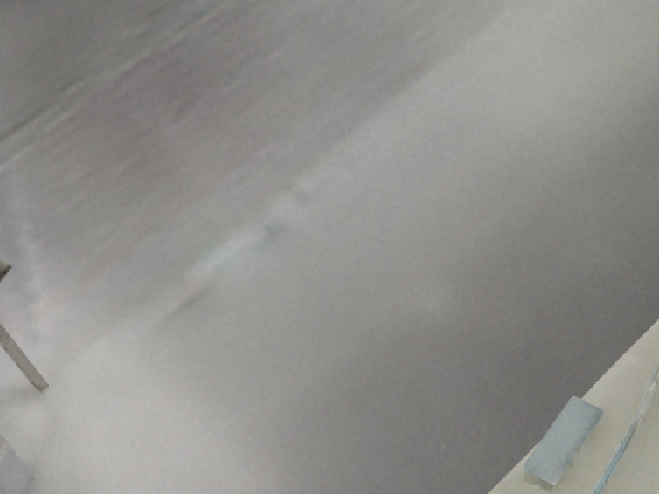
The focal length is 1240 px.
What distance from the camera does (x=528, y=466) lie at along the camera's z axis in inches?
26.14

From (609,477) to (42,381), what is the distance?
0.785 m

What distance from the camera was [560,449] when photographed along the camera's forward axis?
667mm

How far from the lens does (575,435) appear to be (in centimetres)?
67.1

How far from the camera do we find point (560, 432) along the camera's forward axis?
67.4 cm

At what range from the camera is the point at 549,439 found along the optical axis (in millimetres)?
672

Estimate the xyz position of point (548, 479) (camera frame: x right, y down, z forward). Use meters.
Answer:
(0.117, 0.124, 0.659)

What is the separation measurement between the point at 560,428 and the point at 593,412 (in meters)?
0.021

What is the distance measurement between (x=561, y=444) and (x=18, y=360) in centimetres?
73.5

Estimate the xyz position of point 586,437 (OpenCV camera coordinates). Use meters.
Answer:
(0.141, 0.104, 0.673)

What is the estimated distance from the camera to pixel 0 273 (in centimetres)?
109.8

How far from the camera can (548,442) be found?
0.671 meters

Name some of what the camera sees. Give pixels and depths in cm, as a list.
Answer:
- flat rectangular block (558, 444): 66.9 cm

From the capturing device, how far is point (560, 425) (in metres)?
0.677
